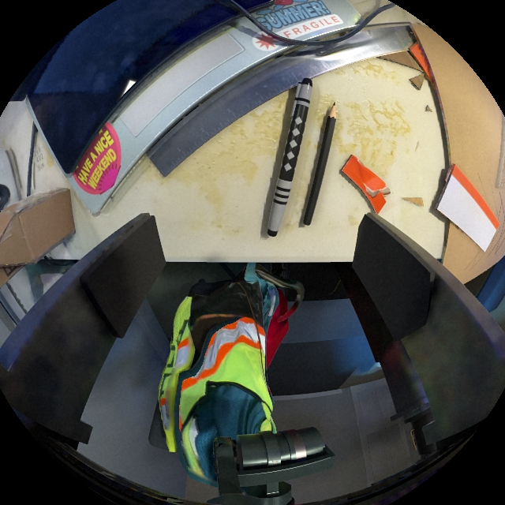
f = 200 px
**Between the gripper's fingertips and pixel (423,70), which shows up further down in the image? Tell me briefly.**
In the image, the gripper's fingertips appear further down.

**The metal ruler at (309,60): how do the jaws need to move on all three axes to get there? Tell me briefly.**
You'd move 4.1 centimeters to the right, 11.3 centimeters up and 9.6 centimeters forward.

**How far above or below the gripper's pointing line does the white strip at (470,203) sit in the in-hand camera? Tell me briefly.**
Roughly 1.9 centimeters up.

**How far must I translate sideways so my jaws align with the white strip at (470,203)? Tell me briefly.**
Something like 27.3 centimeters to the right.

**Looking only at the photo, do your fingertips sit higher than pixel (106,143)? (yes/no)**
No.

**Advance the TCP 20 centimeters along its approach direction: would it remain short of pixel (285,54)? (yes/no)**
no

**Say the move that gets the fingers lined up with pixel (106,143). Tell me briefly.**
13.4 centimeters to the left and 5.4 centimeters up should do it.

